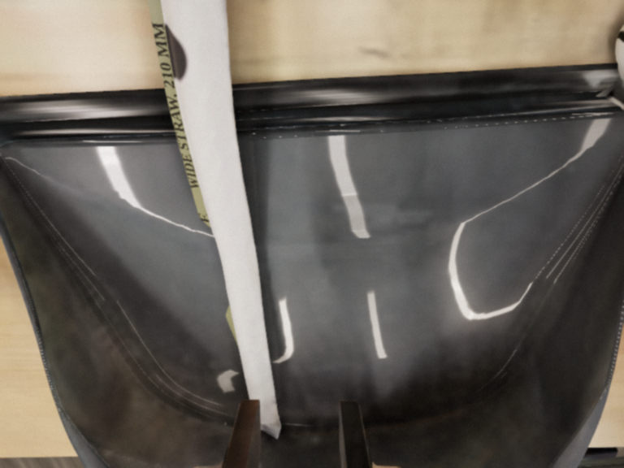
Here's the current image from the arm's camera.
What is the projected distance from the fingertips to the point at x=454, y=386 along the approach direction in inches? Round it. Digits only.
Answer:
4
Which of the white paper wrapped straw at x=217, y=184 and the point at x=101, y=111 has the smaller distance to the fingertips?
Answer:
white paper wrapped straw at x=217, y=184
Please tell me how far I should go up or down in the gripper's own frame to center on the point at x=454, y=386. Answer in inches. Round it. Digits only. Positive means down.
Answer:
2
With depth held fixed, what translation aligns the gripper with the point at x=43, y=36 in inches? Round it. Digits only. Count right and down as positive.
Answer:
-3, -5
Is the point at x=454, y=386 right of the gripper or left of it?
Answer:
right
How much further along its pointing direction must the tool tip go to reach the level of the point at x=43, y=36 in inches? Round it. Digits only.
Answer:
1
